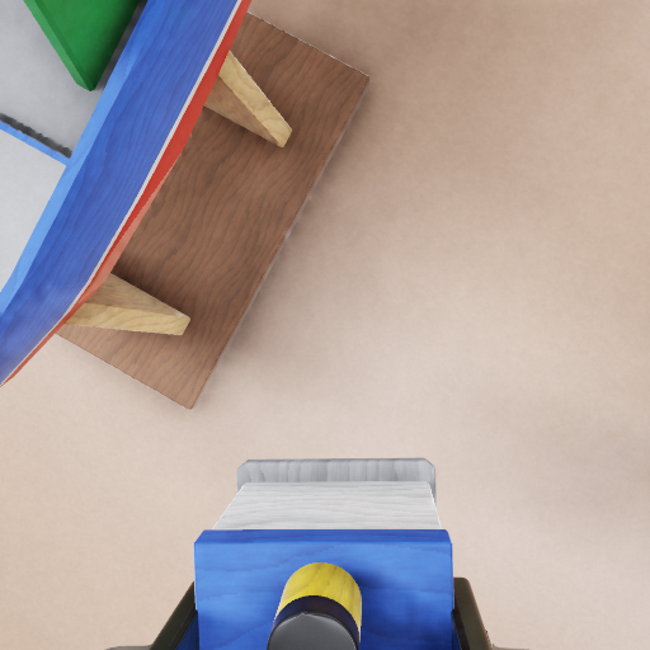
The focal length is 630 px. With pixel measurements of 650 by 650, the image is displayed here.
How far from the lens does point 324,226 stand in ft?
1.245

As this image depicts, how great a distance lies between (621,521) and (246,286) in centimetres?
26.0

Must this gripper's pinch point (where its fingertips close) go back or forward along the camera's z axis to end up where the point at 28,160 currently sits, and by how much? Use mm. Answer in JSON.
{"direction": "forward", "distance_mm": 20}

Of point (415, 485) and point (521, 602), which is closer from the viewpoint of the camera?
point (415, 485)

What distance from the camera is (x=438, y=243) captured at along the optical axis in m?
0.375

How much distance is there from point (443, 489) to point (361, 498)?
0.228 m

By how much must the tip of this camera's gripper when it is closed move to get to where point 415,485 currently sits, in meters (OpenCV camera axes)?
(0.024, -0.027, 0.017)

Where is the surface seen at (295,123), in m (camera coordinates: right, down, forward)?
(-0.017, -0.115, 0.362)

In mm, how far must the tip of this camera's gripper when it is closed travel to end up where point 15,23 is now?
190

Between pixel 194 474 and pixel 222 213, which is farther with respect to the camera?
pixel 194 474

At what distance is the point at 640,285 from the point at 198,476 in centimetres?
28.7

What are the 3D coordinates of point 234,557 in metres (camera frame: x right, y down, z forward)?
(-0.020, 0.050, 0.137)

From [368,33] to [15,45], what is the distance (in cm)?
23.5

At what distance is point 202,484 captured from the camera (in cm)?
39.1

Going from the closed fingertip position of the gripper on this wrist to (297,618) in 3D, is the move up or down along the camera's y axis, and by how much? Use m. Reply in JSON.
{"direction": "up", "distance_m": 0.019}

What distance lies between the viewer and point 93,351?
0.377 metres

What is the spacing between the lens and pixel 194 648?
0.442 feet

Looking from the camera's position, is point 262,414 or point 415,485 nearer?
point 415,485

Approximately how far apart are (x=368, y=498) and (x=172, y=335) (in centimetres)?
23.3

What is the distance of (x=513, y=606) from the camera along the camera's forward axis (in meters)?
0.379

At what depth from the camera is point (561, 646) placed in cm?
37.8

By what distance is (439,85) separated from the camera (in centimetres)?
37.1

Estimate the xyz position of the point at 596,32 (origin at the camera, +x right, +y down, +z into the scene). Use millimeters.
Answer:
(156, -168, 363)

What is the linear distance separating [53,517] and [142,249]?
0.591 feet

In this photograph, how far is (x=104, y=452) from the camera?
39.5cm
